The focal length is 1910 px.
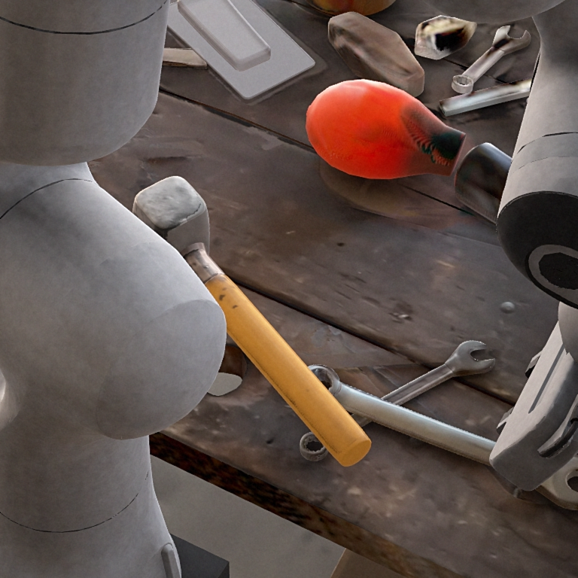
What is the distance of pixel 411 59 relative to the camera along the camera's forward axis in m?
1.678

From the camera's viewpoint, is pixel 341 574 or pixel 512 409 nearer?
pixel 512 409

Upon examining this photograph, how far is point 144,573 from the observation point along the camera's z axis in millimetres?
1249

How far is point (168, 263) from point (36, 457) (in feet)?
0.573

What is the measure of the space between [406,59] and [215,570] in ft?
1.796

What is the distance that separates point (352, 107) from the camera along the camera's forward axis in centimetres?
156.6

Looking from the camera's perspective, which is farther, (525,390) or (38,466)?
(525,390)

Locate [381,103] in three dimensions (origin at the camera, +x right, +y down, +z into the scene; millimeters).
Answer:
(76, -152, 1566)

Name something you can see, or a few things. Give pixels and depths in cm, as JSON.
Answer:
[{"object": "short metal strip", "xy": [181, 54], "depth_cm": 171.3}, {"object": "wooden block", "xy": [366, 61], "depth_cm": 167.8}, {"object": "small spanner", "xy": [509, 45], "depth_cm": 172.1}, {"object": "plastic packaging", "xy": [236, 58], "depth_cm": 168.9}, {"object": "yellow handled grey hammer", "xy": [171, 196], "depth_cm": 147.1}]

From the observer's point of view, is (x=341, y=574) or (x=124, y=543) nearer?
(x=124, y=543)

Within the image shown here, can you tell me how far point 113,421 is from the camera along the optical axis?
1.016m

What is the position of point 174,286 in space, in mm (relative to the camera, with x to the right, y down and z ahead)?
(-61, -1, 1015)

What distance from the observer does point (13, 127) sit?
3.140 ft

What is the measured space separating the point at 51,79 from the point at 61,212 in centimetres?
11.8

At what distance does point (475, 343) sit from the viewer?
1492mm

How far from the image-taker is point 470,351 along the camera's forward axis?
1.488 m

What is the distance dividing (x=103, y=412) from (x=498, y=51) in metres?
0.810

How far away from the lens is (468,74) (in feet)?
5.558
